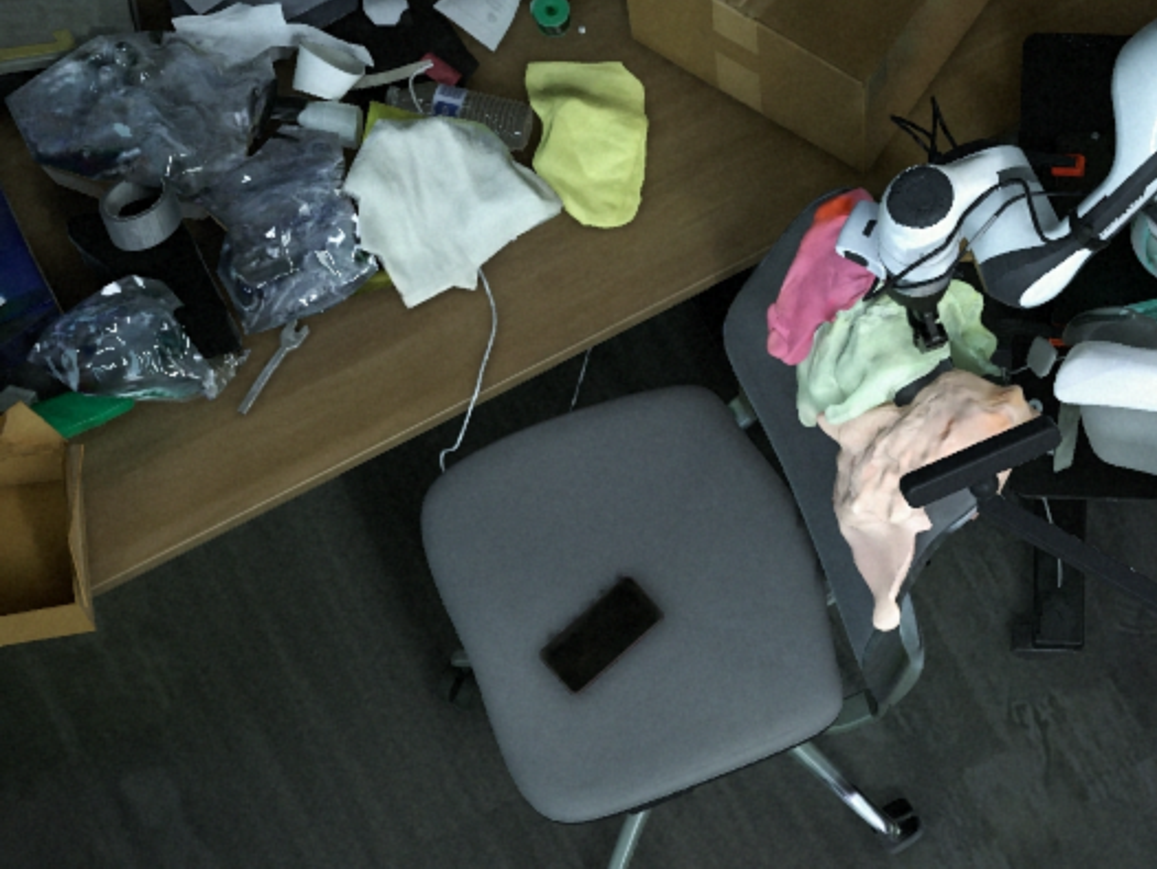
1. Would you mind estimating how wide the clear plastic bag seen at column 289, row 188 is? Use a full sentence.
The physical width of the clear plastic bag seen at column 289, row 188 comes out to 0.17 meters.
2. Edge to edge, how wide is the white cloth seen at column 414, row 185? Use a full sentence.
In reality, the white cloth seen at column 414, row 185 is 0.21 meters wide.
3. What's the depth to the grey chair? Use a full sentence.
The z-distance from the camera to the grey chair is 4.97 meters.
